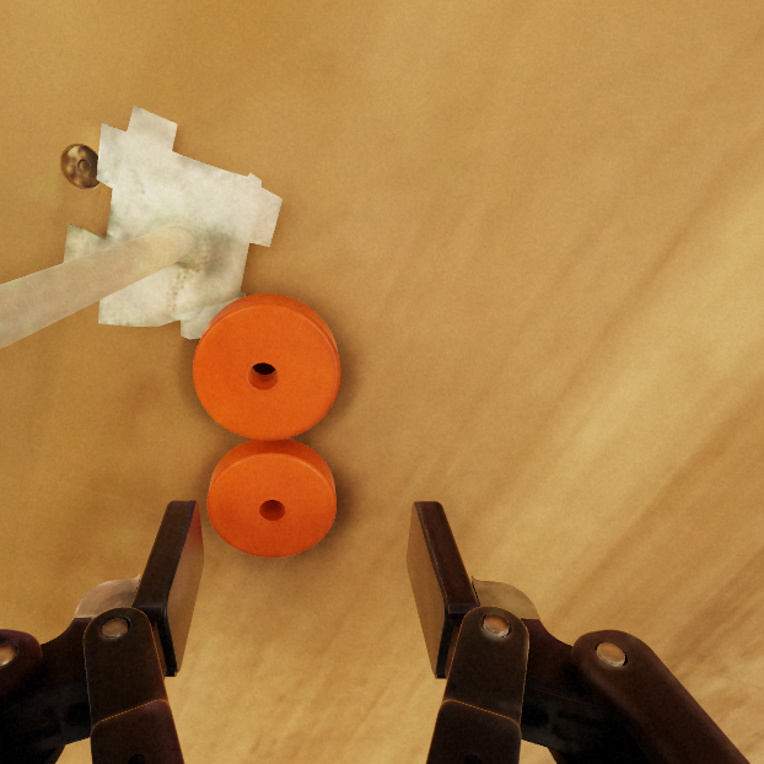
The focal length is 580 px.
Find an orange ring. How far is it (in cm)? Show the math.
Pixel: (258, 473)
Edge pixels: (207, 498), (336, 498)
Size in pixels = 336 - 207 = 129 px
Actual size ~ 3.6 cm
Distance = focal length * actual size / size in pixels = 580 * 3.6 / 129 = 16.2 cm
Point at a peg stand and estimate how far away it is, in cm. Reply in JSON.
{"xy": [172, 203], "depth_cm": 13.0}
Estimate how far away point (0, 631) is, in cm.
10.5
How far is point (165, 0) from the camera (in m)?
0.115
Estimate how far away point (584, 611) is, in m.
0.203
